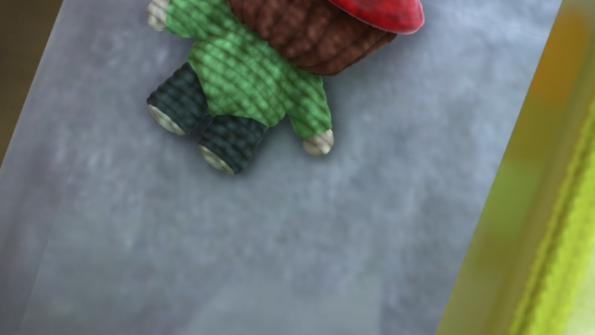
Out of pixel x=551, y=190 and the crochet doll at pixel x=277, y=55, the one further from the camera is the crochet doll at pixel x=277, y=55.
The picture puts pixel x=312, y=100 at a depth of 9.0 inches.
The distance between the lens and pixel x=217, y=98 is 8.8 inches.
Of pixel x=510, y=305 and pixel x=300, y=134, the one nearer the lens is pixel x=510, y=305.
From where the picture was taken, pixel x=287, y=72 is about 8.9 inches away.
